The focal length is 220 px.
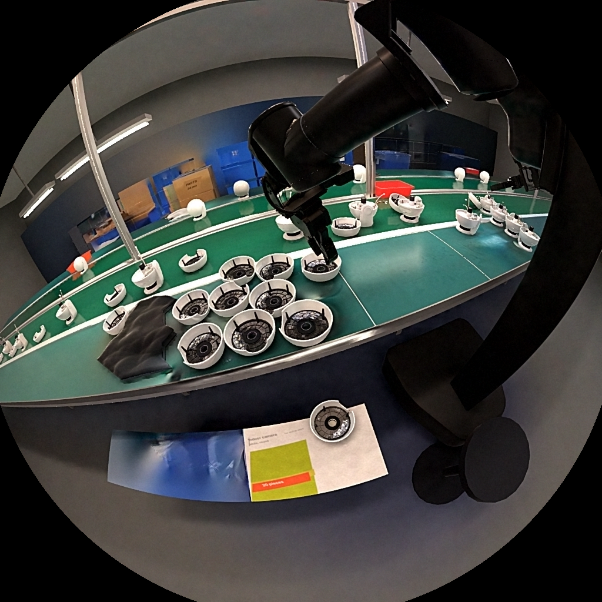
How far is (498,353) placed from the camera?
0.484 m

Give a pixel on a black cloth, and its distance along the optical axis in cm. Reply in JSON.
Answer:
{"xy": [130, 360], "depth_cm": 44.7}

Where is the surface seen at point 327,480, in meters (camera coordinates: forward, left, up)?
(0.423, -0.068, -0.453)

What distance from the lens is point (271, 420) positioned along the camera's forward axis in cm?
102.5

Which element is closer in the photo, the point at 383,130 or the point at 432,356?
the point at 383,130

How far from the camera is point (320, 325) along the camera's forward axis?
0.489 m

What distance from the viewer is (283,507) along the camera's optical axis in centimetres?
68.2

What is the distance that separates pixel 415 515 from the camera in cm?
54.5

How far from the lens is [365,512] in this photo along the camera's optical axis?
2.023 ft

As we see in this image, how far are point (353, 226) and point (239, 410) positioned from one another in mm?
1084

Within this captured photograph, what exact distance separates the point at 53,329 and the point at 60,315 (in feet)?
0.809

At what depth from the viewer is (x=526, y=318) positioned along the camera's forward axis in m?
0.367

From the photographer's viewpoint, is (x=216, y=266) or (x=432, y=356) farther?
(x=432, y=356)

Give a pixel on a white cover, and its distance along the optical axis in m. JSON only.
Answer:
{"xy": [194, 348], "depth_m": 0.474}

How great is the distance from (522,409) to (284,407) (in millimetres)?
1474

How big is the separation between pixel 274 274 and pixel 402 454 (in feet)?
3.289

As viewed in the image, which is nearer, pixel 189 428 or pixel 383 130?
pixel 383 130

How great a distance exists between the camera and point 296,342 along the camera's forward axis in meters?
0.437

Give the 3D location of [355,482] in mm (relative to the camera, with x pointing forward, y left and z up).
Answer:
(406, -138, -457)
